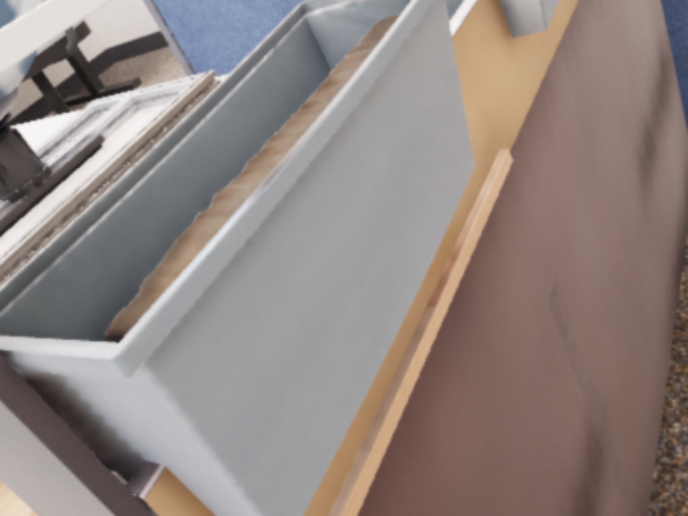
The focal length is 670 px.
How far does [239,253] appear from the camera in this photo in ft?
0.66

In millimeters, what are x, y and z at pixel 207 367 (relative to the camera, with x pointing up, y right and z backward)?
(-31, -39, -194)

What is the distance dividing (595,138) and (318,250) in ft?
1.71

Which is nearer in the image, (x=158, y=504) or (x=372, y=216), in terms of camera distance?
(x=158, y=504)

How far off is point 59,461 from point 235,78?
0.19m

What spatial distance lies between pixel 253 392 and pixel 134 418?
1.44 inches

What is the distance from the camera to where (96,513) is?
0.759 feet

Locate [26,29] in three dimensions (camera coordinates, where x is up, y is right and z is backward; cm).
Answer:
(6.8, -9.5, -19.2)

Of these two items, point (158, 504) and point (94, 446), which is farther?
point (94, 446)

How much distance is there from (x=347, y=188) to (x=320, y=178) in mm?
20

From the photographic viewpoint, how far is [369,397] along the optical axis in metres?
0.34

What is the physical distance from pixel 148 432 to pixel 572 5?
576mm

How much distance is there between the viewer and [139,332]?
0.17 m

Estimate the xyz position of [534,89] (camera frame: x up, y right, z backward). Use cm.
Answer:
(13.5, 15.2, -53.4)

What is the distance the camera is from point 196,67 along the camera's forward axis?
63.26 inches

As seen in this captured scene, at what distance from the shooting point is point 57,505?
254 millimetres

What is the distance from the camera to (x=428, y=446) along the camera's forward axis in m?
0.39

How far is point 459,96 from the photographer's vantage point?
0.35m

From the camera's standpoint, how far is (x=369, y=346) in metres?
0.28

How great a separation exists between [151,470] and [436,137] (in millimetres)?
195

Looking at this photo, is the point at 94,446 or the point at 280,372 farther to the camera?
the point at 94,446
